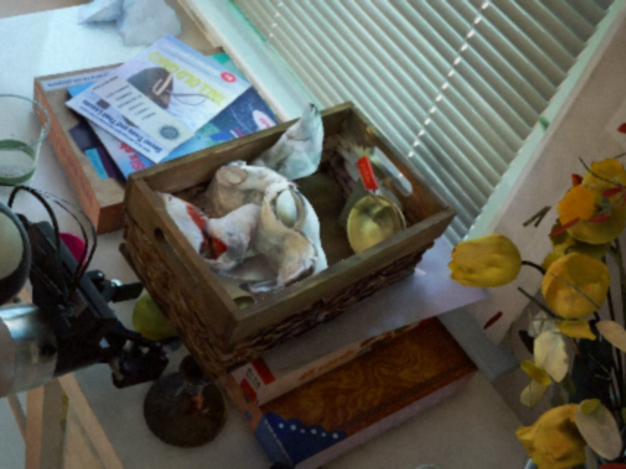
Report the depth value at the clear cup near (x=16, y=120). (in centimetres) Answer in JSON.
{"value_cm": 107.2}
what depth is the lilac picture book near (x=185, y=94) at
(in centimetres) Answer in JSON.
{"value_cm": 120.1}
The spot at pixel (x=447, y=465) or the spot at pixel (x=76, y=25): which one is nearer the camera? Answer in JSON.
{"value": "spot at pixel (x=447, y=465)"}
